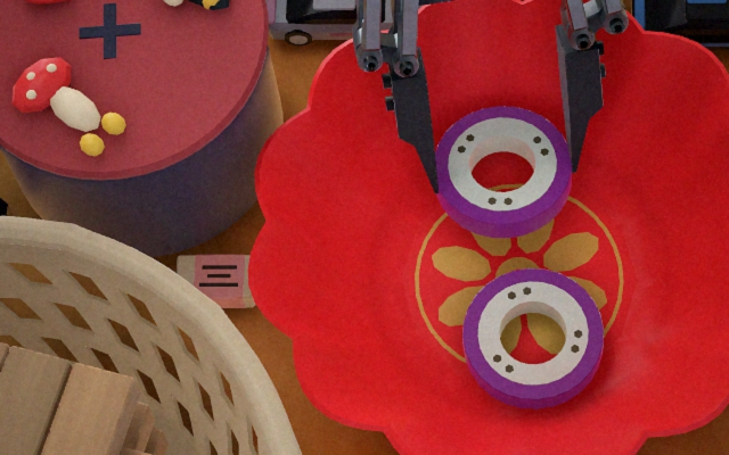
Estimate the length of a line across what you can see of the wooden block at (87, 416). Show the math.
Real size ≈ 2.5 cm
Edge pixels: (58, 406), (127, 430)
Apparent size = √((127 − 58)² + (430 − 406)²) = 73 px
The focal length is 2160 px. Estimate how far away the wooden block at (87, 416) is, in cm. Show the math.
Depth = focal length × real size / apparent size = 2160 × 2.5 / 73 = 74.0 cm
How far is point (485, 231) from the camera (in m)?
0.812
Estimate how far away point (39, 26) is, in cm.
79.0
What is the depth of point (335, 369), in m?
0.781
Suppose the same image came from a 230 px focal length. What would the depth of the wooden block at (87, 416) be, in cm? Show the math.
Depth = focal length × real size / apparent size = 230 × 2.5 / 73 = 7.9 cm
